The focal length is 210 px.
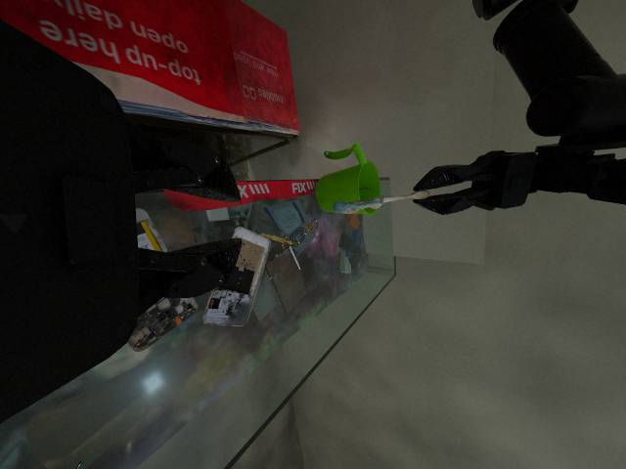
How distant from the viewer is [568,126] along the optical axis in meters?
0.298

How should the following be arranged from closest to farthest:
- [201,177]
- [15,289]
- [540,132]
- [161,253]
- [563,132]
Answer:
[15,289]
[161,253]
[201,177]
[563,132]
[540,132]

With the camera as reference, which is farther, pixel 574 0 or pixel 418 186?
pixel 574 0

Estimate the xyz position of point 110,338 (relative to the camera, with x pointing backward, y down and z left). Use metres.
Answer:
(-0.060, 0.030, 0.059)

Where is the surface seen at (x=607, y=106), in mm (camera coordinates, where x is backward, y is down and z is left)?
(-279, -171, -395)

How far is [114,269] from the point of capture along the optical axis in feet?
0.202

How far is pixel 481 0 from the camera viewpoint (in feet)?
1.183

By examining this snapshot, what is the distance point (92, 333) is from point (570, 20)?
622 mm

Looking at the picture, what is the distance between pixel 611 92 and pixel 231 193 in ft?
1.623

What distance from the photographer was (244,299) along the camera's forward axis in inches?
13.82

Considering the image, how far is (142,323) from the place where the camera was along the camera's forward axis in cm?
24.4

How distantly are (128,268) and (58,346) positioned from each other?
0.075 feet

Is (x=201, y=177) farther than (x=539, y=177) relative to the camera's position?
No

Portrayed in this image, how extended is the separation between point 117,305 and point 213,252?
7.4 centimetres

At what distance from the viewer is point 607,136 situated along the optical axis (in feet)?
1.107

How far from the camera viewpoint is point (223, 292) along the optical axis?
12.68 inches

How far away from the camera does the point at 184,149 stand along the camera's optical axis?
10.9cm
